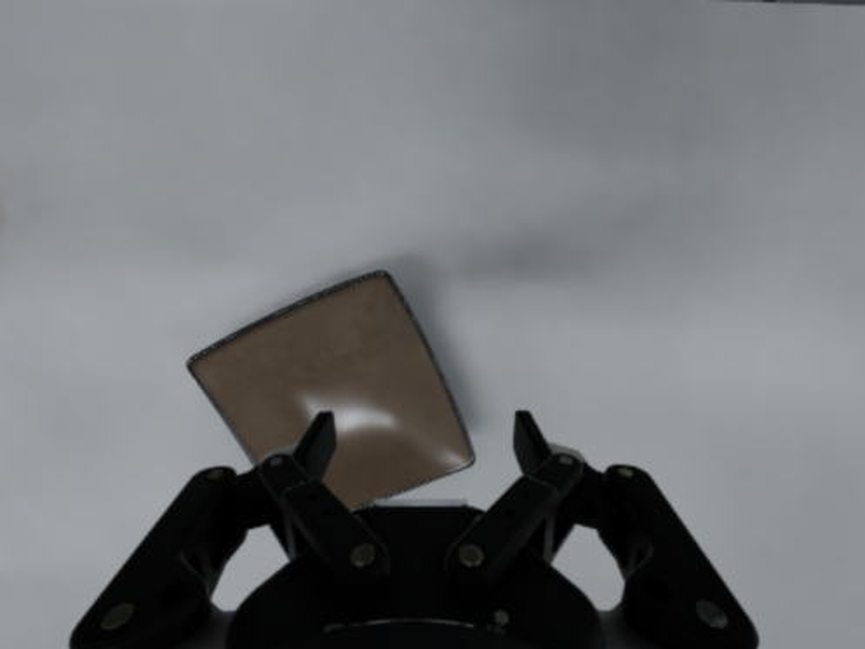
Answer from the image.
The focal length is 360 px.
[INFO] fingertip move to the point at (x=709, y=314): Right: 11.6 in / up: 0.3 in / forward: 7.9 in
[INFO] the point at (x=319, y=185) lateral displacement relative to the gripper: Left: 4.1 in
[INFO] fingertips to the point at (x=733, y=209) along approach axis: 8.2 in
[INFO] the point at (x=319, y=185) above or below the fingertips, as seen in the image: Above
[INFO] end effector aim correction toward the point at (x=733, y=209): Right: 11.7 in / up: 4.3 in
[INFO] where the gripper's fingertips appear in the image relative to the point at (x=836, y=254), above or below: Below
